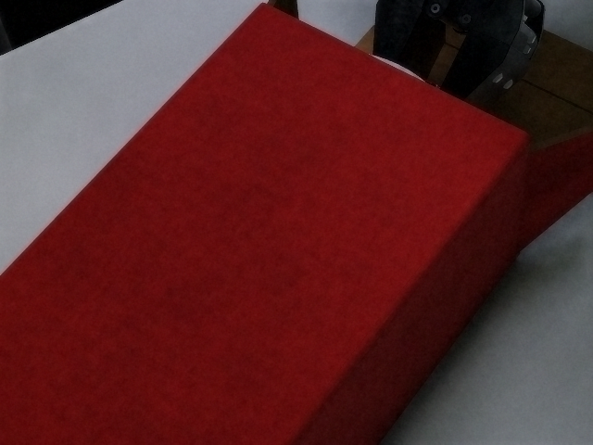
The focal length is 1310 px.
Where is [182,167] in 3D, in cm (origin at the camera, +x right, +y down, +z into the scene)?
(-3.3, -1.6, 37.8)

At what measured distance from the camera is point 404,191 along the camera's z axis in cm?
36.7

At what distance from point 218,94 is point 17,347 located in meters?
0.10

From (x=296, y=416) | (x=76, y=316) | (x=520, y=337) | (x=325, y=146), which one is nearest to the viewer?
(x=296, y=416)

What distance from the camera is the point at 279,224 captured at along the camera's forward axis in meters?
0.36

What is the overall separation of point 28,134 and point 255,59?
0.12 m

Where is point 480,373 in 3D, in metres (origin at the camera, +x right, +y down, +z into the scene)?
(0.057, 0.047, 0.409)

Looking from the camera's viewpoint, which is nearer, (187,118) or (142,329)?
(142,329)

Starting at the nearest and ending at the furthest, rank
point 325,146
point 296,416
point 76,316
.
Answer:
point 296,416 < point 76,316 < point 325,146

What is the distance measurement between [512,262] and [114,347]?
14.4 cm

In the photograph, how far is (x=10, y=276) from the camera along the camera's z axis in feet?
1.19

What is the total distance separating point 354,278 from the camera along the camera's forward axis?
35.2 centimetres

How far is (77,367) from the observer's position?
344 mm

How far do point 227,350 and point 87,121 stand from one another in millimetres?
163

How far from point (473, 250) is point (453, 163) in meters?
0.03

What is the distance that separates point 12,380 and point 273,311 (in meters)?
0.07

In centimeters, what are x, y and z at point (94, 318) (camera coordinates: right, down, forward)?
(-5.4, 2.6, 35.2)

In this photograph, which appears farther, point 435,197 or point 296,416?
point 435,197

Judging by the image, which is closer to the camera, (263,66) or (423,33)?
(263,66)

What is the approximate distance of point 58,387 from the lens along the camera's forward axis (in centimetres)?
34.1

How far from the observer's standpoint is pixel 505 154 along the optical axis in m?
0.37

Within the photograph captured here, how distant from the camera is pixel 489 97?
17.26 inches

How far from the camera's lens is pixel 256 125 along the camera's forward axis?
0.38m
